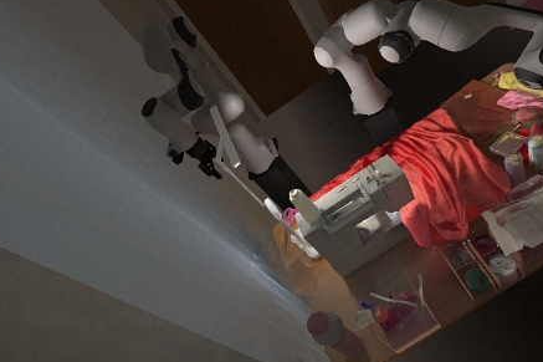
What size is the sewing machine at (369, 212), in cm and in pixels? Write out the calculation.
True span ≈ 35.2 cm
Edges: (315, 249), (410, 186)
Span in pixels = √((410 − 315)² + (249 − 186)²) = 114 px
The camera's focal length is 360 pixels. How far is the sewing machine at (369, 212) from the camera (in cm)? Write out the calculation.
Depth = focal length × true span ÷ span in pixels = 360 × 35.2 ÷ 114 = 111.2 cm
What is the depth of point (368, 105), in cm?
153.1
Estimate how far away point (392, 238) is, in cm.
123.1
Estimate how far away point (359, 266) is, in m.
1.281
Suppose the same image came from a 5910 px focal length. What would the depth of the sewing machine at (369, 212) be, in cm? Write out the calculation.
Depth = focal length × true span ÷ span in pixels = 5910 × 35.2 ÷ 114 = 1824.8 cm
